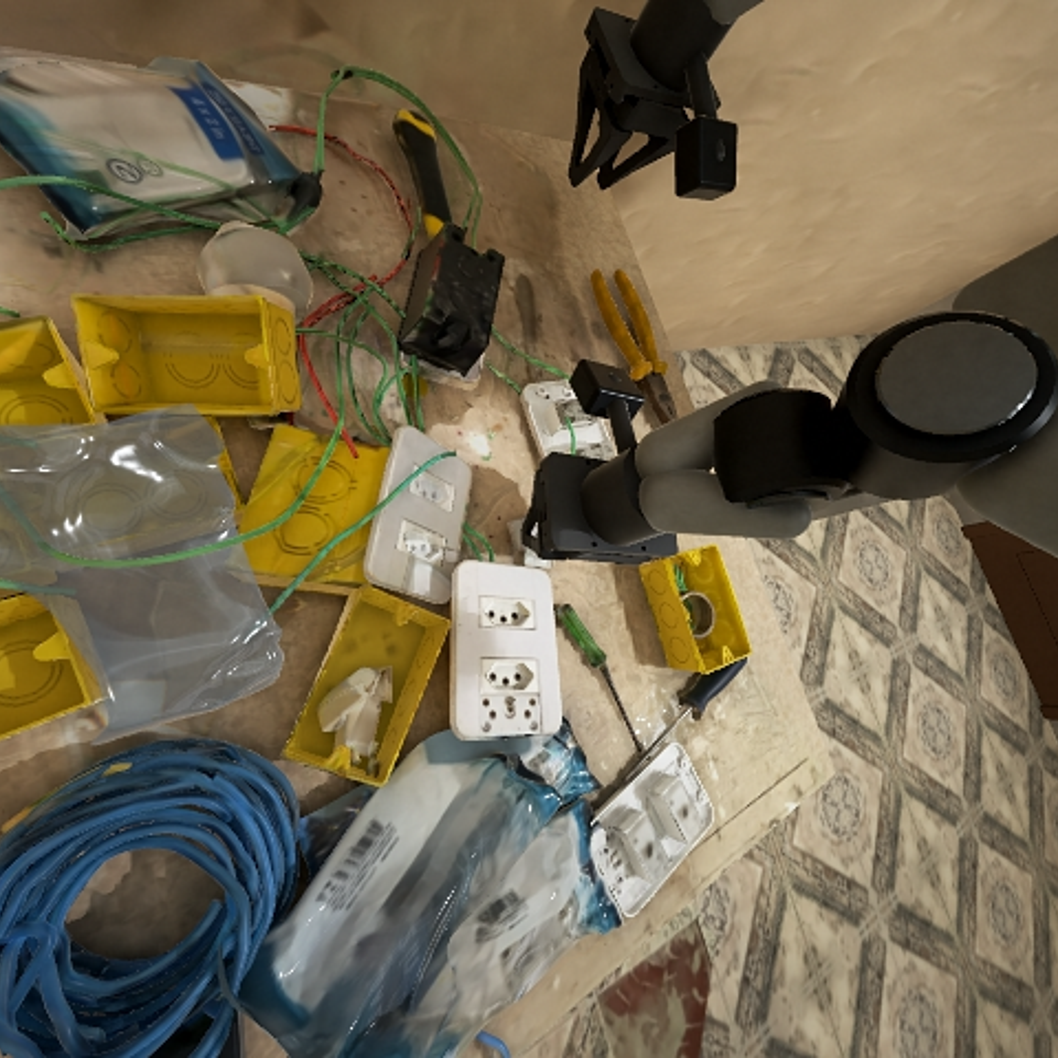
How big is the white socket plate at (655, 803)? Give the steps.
Physical size ≈ 11.8 cm
Edge pixels: (604, 874), (698, 780)
Size in pixels = √((698 − 604)² + (874 − 780)²) = 133 px
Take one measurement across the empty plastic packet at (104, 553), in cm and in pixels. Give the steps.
Physical size ≈ 16.0 cm
Edge pixels: (64, 423), (157, 724)
Size in pixels = √((157 − 64)² + (724 − 423)²) = 315 px
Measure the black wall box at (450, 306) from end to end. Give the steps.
Physical size ≈ 10.2 cm
Edge pixels: (435, 365), (466, 245)
Size in pixels = √((466 − 435)² + (365 − 245)²) = 124 px
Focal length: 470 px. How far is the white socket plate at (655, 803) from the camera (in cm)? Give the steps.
Distance = focal length × physical size ÷ size in pixels = 470 × 11.8 ÷ 133 = 41.7 cm
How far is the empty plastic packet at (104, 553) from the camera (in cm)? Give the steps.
Distance = focal length × physical size ÷ size in pixels = 470 × 16.0 ÷ 315 = 23.9 cm
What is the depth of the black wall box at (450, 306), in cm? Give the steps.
Distance = focal length × physical size ÷ size in pixels = 470 × 10.2 ÷ 124 = 38.7 cm
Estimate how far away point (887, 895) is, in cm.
150.4
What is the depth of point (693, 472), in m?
0.258
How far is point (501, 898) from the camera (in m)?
0.317
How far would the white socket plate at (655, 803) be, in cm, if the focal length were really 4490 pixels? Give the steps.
Distance = focal length × physical size ÷ size in pixels = 4490 × 11.8 ÷ 133 = 398.4 cm
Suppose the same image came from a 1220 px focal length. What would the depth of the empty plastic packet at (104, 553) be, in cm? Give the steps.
Distance = focal length × physical size ÷ size in pixels = 1220 × 16.0 ÷ 315 = 62.0 cm
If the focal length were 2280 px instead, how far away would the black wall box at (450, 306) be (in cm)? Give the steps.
Distance = focal length × physical size ÷ size in pixels = 2280 × 10.2 ÷ 124 = 187.5 cm
